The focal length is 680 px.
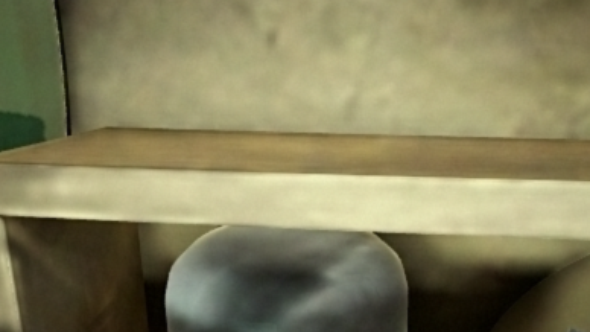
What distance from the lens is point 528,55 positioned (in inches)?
4.34

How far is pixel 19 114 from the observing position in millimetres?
113

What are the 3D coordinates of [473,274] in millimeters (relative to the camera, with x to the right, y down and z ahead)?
(32, 19, 120)

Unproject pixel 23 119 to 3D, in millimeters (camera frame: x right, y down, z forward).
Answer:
(-44, -7, 115)

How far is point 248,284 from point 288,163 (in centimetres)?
1.8

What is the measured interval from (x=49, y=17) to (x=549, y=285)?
0.10m

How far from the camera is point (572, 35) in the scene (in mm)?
108

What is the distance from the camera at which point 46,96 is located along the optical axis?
12.0 cm

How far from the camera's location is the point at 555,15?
0.353 ft

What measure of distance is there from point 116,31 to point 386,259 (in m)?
0.06

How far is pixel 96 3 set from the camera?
122mm

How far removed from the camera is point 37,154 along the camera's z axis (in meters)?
0.09

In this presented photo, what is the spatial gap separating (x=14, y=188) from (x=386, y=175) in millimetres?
46

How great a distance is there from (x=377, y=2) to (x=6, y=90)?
0.06m

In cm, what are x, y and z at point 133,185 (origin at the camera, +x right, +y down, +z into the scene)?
(-1.9, 0.2, 8.3)

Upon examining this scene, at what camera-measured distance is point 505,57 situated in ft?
0.36

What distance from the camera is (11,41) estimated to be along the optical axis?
11.0 cm
